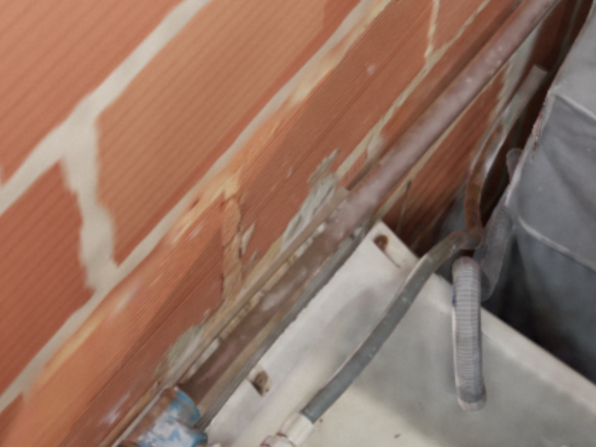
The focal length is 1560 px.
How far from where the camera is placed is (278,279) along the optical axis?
131.5 cm

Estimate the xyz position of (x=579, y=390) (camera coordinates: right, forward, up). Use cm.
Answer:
(25.0, 138.2, -14.8)

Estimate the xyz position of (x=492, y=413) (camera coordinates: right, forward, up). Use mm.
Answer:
(186, 1482, -181)

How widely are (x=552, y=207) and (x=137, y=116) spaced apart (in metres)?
0.758

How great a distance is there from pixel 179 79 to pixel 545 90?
3.517ft

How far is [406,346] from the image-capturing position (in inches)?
58.53

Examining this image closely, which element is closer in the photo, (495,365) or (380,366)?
(495,365)

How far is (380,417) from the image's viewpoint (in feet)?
5.268

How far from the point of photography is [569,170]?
1558 mm

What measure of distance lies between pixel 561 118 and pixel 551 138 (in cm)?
5.0

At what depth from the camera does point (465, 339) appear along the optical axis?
136.7cm

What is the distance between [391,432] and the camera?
160.3cm

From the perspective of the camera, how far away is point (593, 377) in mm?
1843

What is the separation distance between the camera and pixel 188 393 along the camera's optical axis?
4.096ft

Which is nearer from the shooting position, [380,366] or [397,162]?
[397,162]

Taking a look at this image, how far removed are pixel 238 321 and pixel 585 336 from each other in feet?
2.050

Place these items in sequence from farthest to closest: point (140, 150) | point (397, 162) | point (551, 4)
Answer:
point (551, 4) → point (397, 162) → point (140, 150)
